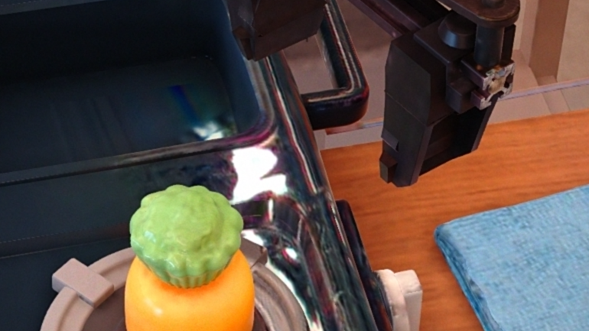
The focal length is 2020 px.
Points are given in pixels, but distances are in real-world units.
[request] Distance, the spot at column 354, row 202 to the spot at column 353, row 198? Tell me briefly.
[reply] Looks like 0.2 cm.
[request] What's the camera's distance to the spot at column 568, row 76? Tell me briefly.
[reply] Approximately 177.6 cm.
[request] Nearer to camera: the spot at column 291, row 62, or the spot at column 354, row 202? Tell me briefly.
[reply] That's the spot at column 354, row 202.
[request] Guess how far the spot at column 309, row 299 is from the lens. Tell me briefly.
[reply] About 61.5 cm.
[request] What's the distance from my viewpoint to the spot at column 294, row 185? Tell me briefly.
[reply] The spot at column 294, row 185 sits about 64.2 cm away.
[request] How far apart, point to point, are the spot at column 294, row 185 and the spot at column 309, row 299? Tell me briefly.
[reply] ~4.4 cm
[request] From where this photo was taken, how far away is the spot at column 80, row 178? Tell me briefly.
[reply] About 64.2 cm.
